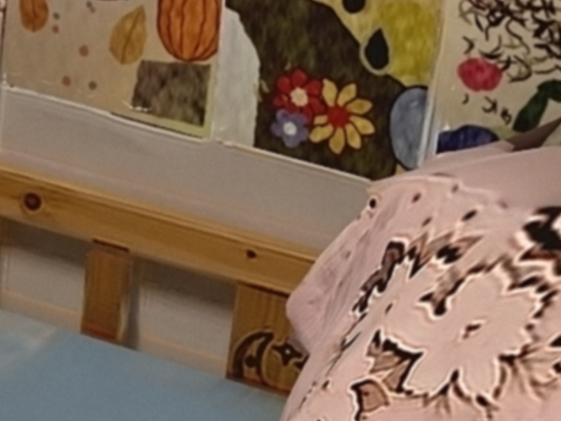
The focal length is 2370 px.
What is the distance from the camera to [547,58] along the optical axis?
256.0 centimetres

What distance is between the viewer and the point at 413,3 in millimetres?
2596

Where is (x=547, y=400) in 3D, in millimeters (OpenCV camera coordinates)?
(203, 145, 1819)

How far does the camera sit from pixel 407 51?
103.02 inches

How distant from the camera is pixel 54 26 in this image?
9.104ft

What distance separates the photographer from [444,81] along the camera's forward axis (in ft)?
8.564

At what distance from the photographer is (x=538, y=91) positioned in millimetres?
2575

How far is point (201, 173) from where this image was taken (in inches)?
109.06

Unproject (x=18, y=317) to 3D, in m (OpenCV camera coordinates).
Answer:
(-0.315, 0.129, 2.829)

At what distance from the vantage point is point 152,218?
2.740 m

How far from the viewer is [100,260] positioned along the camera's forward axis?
278.1 cm

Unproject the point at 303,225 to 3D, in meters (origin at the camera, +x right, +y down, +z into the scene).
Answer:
(0.026, 0.018, 2.741)
